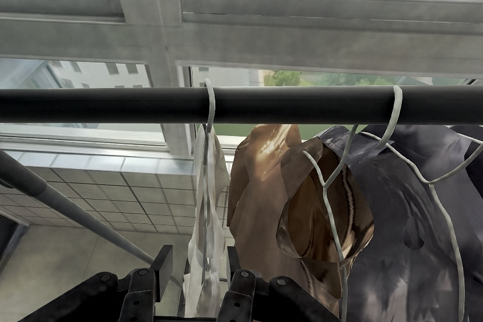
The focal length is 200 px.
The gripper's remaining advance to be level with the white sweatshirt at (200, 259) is 4.9 cm.
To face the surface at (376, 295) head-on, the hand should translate 21.6 cm right and 9.5 cm down.
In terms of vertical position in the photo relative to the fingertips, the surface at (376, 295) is further down.
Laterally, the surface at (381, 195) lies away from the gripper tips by 24.1 cm right.
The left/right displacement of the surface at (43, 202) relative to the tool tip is 21.1 cm left.
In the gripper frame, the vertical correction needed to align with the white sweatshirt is 2.9 cm down.
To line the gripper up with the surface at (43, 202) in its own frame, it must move 2.0 cm up.
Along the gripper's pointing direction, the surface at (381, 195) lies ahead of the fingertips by 12.9 cm.
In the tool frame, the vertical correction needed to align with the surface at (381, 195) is 2.6 cm up.
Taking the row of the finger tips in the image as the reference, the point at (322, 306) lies below it.
